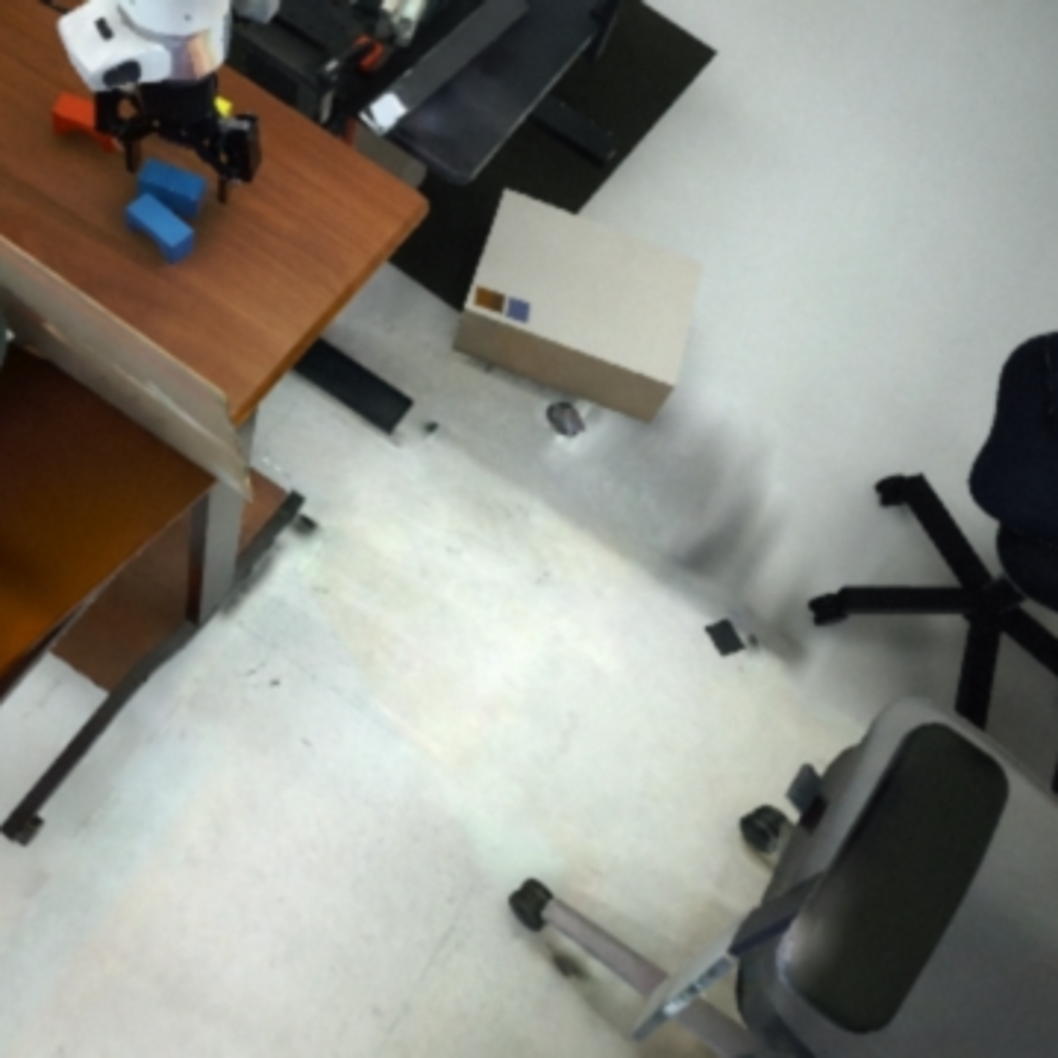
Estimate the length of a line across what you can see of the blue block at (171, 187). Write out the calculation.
Real size ≈ 6.6 cm
Edge pixels: (138, 175), (205, 200)
Size in pixels = √((205 - 138)² + (200 - 175)²) = 72 px
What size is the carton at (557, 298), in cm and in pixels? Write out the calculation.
Real size ≈ 38.2 cm
Edge pixels: (476, 268), (684, 345)
Size in pixels = √((684 - 476)² + (345 - 268)²) = 222 px
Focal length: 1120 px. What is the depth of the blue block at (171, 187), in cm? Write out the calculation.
Distance = focal length × real size / size in pixels = 1120 × 6.6 / 72 = 102.7 cm
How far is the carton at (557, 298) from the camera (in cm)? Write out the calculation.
Distance = focal length × real size / size in pixels = 1120 × 38.2 / 222 = 192.7 cm
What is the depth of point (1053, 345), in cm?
152.0
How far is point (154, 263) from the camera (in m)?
1.059
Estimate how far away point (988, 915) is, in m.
1.136
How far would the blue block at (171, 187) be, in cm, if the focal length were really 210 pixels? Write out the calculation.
Distance = focal length × real size / size in pixels = 210 × 6.6 / 72 = 19.2 cm
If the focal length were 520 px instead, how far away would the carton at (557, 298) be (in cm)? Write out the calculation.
Distance = focal length × real size / size in pixels = 520 × 38.2 / 222 = 89.5 cm
